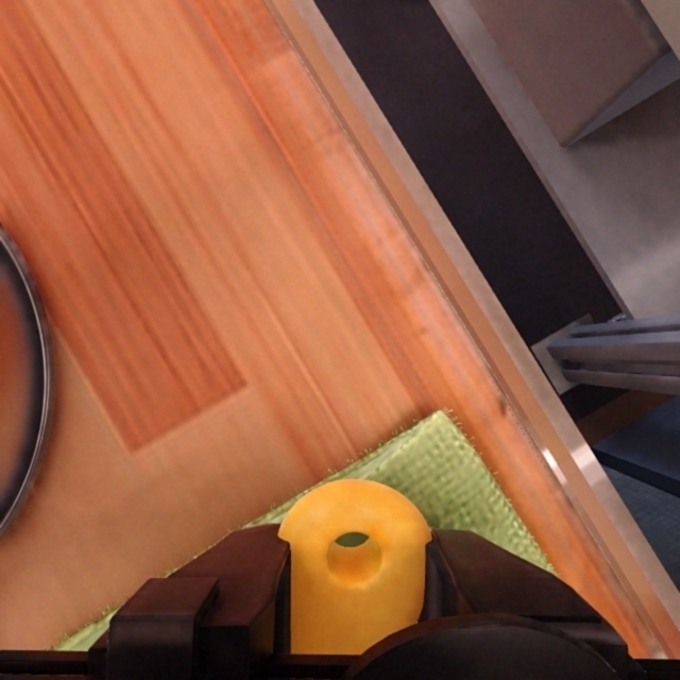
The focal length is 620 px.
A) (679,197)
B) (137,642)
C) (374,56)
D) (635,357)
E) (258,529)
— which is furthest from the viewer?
(374,56)

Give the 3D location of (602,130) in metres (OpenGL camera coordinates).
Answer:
(0.202, 0.161, -0.476)

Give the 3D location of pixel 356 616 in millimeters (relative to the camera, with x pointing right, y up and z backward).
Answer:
(3, -45, -101)

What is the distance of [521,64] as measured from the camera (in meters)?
0.457

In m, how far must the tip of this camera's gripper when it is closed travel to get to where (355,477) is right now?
0.025

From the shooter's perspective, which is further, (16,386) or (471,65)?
(471,65)

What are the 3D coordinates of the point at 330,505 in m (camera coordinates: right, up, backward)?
(-0.002, -0.028, -0.104)

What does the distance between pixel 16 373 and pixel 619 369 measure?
1.444 ft

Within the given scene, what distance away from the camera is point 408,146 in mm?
668

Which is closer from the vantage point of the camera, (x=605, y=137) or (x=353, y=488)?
(x=353, y=488)

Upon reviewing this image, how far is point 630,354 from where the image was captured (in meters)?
0.415

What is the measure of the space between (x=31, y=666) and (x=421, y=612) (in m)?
0.063

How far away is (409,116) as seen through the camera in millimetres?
668

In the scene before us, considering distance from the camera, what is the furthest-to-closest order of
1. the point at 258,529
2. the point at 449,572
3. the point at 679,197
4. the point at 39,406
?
the point at 679,197, the point at 39,406, the point at 258,529, the point at 449,572

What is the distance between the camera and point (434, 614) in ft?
0.305

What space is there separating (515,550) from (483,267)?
56.0 centimetres

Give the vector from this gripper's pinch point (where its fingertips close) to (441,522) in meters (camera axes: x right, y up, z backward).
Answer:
(0.019, 0.007, -0.016)

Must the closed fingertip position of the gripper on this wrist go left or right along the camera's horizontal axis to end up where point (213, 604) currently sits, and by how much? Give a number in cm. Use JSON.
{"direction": "left", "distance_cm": 1.8}

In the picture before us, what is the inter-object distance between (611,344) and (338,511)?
38.5cm

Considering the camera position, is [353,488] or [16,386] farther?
[16,386]

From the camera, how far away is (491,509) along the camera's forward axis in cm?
13.0

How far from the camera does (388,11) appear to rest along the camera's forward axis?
0.671 metres

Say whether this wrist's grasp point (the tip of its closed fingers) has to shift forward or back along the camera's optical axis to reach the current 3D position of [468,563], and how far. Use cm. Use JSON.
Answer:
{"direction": "back", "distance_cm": 2.7}

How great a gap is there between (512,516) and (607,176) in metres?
0.416

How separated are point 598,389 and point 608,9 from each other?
0.416 meters

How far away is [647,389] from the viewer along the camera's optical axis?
1.381 ft

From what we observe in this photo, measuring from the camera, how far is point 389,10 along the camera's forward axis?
671 mm
